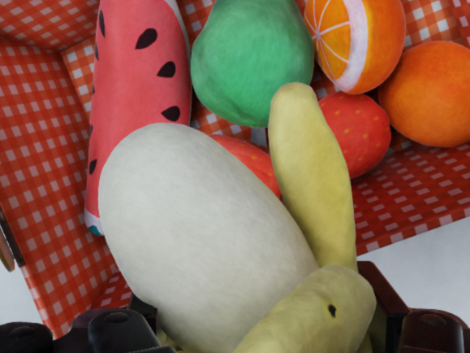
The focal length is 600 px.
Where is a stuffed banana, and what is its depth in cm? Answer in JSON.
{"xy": [222, 307], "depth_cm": 13.1}
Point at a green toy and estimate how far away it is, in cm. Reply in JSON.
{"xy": [230, 51], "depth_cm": 27.9}
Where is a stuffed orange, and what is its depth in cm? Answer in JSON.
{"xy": [358, 2], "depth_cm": 26.9}
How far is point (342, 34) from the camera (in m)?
0.273
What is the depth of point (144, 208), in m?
0.130
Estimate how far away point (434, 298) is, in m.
0.350
